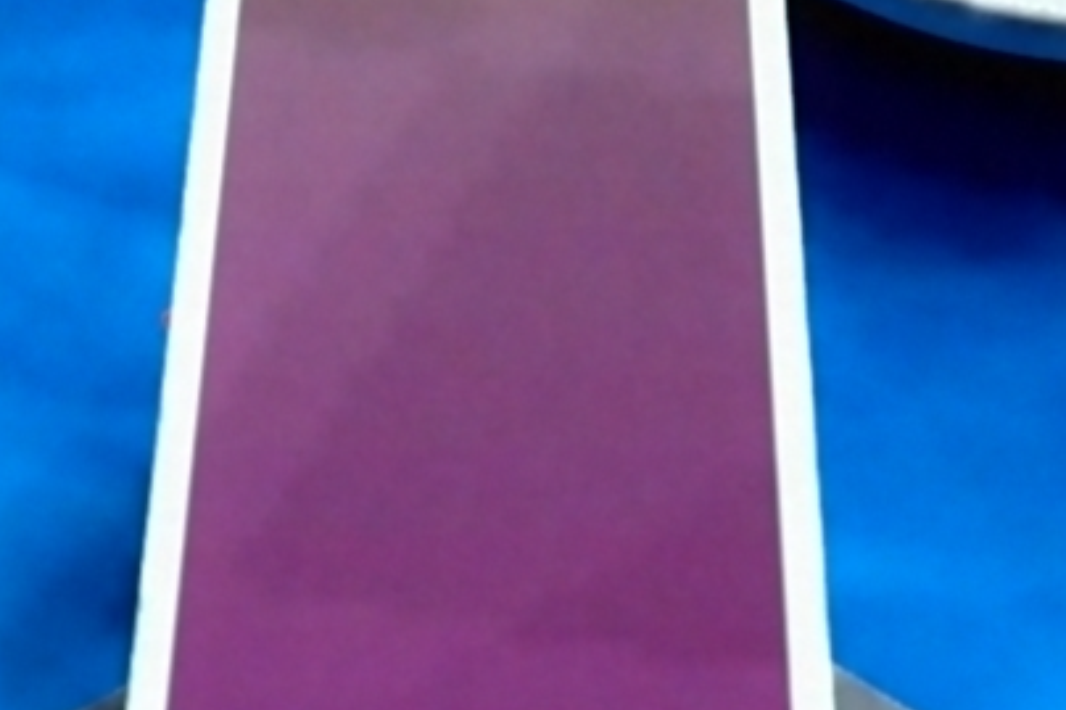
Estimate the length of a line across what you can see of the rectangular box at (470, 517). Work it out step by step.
True size: about 3.7 cm
Opposite edges: (148, 517), (817, 517)
Size in the image = 817 - 148 = 669 px
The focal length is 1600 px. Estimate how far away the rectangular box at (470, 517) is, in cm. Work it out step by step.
Distance = focal length * true size / size in the image = 1600 * 3.7 / 669 = 8.8 cm
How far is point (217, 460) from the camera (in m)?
0.09
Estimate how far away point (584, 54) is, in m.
0.10
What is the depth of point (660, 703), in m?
0.09
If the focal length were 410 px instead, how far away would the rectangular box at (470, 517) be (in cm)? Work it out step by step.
Distance = focal length * true size / size in the image = 410 * 3.7 / 669 = 2.3 cm
